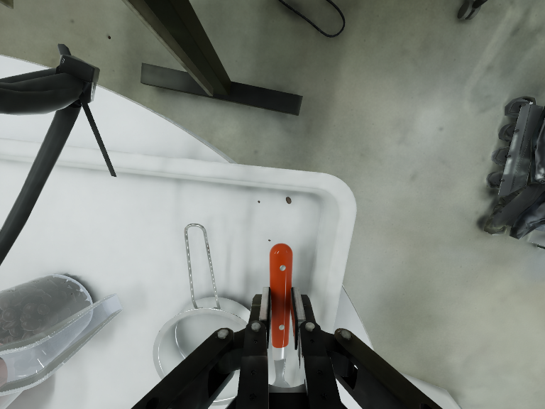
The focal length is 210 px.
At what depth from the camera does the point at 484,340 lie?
1.025m

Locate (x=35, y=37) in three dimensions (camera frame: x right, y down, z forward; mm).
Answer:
(-942, -663, 815)

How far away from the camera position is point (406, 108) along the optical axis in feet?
2.743

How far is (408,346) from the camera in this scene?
103.9 cm

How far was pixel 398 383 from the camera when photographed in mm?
88

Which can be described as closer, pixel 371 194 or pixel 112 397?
pixel 112 397

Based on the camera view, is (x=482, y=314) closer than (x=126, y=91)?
No

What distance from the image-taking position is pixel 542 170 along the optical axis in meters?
0.763

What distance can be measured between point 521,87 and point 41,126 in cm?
140.3

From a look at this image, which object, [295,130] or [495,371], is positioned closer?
[295,130]

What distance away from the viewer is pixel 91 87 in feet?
0.232

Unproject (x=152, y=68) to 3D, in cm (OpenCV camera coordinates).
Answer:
(-44.9, -51.0, 77.2)

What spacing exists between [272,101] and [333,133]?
279 mm

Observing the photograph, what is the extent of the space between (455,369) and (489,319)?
1.034ft

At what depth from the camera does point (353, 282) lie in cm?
98.1

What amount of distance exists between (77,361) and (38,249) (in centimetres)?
12.6

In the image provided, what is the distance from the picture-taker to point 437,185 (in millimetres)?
890
